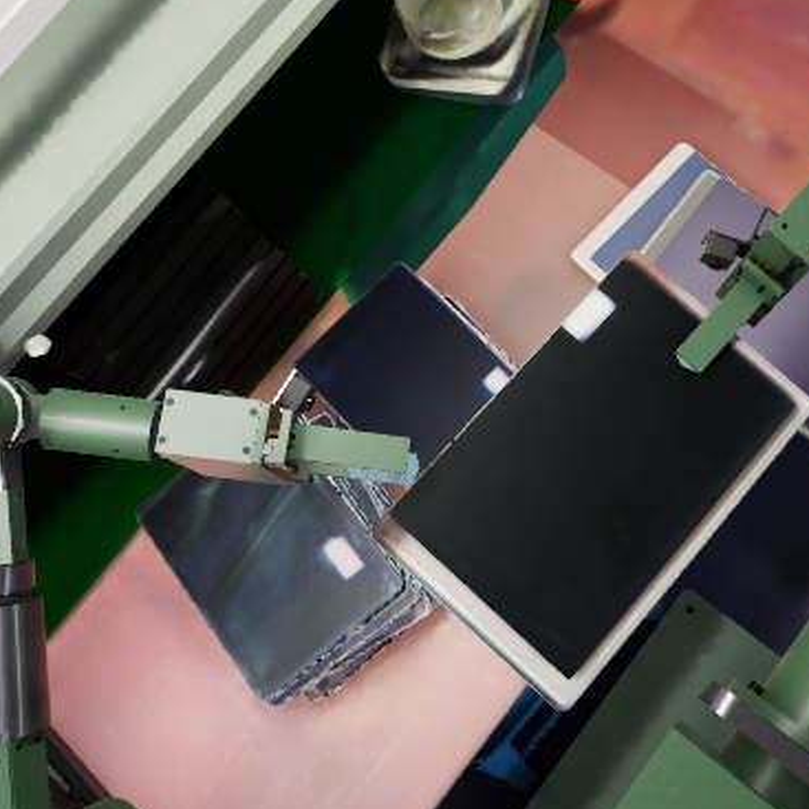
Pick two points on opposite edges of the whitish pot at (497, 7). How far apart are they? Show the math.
True size ≈ 17.4 cm
Opposite edges: (392, 10), (539, 41)
Apparent size = √((539 - 392)² + (41 - 10)²) = 150 px
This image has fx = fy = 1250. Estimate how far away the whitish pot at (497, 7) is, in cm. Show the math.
Depth = focal length · true size / apparent size = 1250 · 17.4 / 150 = 145.0 cm
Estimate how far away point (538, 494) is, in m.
0.893
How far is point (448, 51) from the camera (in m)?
1.412
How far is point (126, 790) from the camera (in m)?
1.277
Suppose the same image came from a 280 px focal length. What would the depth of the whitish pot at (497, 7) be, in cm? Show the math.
Depth = focal length · true size / apparent size = 280 · 17.4 / 150 = 32.5 cm
